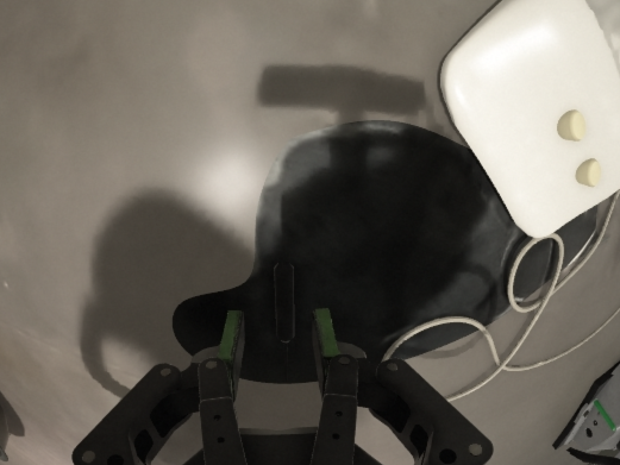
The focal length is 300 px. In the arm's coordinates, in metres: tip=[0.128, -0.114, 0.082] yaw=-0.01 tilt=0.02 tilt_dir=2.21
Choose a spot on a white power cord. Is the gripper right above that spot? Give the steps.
White power cord: pixel (436, 321)
Going straight down, the gripper lands at: (278, 314)
Offset right in the picture ≈ 0.108 m
Offset up in the picture ≈ -0.019 m
Picture right, in the arm's axes = (cos(yaw), sin(yaw)) = (cos(-0.01), sin(-0.01)) = (1.000, -0.010)
Picture up, in the arm's axes = (-sin(yaw), cos(yaw)) = (0.010, 1.000)
Move = offset right × picture right + offset up × picture up = 0.108 × (1.000, -0.010) + (-0.019) × (0.010, 1.000) = (0.108, -0.020) m
Goal = tip + move = (0.128, -0.114) + (0.108, -0.020) = (0.236, -0.134) m
Length of the move = √(0.108² + (-0.020)²) = 0.110 m
Lined up (within 0.02 m)? 0.110 ≥ 0.02, so no
